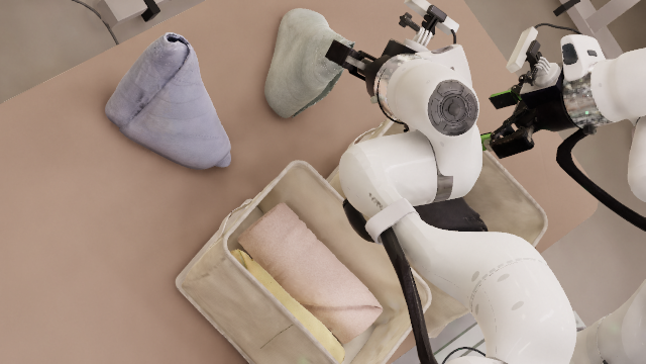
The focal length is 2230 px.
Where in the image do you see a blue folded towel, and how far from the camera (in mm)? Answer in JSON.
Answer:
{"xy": [187, 124], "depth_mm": 3138}

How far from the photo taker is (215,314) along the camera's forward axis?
3.101 meters

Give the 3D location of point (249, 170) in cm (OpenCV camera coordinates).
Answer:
(-10.7, -1.7, 326.5)

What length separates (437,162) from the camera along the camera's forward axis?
2.854m

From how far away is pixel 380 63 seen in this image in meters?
2.989

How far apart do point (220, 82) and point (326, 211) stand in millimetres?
277

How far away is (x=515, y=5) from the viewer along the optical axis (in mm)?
5036

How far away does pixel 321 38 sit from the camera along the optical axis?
3.247m

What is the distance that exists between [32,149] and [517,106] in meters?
0.686

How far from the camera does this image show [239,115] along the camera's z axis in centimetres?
329.8

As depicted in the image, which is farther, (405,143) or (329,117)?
(329,117)

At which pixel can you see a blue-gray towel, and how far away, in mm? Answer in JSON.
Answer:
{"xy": [300, 35], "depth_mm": 3318}

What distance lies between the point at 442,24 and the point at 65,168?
559 mm

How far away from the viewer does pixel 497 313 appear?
2.650 m

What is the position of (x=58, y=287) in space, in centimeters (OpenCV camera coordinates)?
(-35.7, 14.2, 300.5)

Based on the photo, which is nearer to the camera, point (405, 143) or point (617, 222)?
point (405, 143)

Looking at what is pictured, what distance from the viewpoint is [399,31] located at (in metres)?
3.544

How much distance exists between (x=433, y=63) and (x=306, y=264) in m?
0.414

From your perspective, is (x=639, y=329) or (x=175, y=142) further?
(x=639, y=329)
